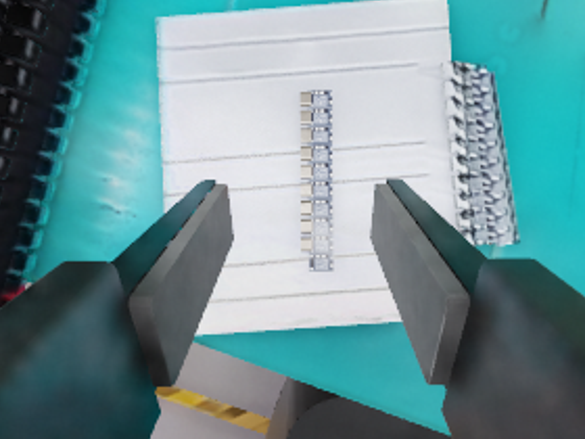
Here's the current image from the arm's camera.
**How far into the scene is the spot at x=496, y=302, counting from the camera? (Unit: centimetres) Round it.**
Roughly 4 centimetres.

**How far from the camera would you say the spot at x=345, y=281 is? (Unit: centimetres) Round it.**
Roughly 19 centimetres.

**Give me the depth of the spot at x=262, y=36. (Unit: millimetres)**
Roughly 193 millimetres.

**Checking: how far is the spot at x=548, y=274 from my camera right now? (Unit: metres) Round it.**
Roughly 0.03 metres.

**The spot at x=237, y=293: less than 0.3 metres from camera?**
Yes.

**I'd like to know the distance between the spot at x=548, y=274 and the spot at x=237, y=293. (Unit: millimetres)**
Roughly 175 millimetres.

